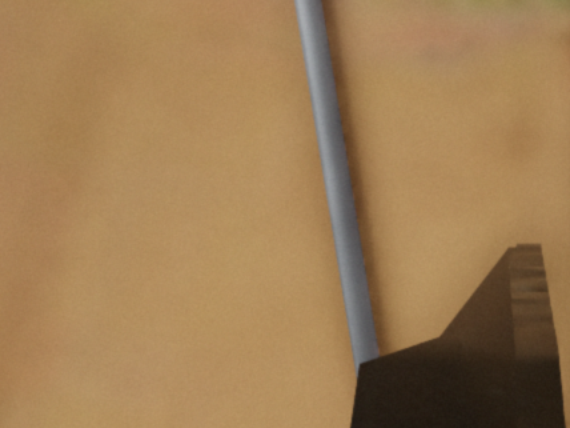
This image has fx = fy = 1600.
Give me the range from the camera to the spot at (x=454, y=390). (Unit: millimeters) about 95 mm
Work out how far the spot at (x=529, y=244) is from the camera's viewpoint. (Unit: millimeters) about 128 mm
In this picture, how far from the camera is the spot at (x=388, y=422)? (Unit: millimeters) about 92 mm
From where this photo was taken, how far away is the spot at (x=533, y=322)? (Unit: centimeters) about 10.5 cm
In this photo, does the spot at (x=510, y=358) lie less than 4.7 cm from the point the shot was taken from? nope
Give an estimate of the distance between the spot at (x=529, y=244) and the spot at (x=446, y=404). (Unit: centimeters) about 3.7 cm
